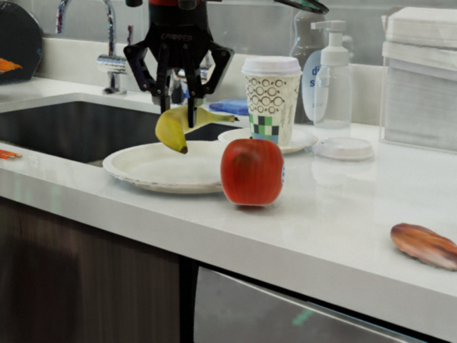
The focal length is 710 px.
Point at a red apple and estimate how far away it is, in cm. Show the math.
Pixel: (262, 182)
Endpoints: (252, 138), (252, 205)
Apparent size = 205 - 138 = 67 px
Actual size: about 7.2 cm
Distance = focal length * actual size / apparent size = 710 * 7.2 / 67 = 76.3 cm
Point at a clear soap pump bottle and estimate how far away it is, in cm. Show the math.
Pixel: (336, 106)
Endpoints: (331, 20), (333, 128)
Apparent size = sqrt((333 - 331)^2 + (128 - 20)^2) = 108 px
Actual size: about 18.0 cm
Distance = focal length * actual size / apparent size = 710 * 18.0 / 108 = 118.3 cm
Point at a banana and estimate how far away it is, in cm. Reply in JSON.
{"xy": [172, 130], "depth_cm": 81.9}
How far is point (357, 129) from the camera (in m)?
1.210
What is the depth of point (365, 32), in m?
1.240
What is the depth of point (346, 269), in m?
0.633
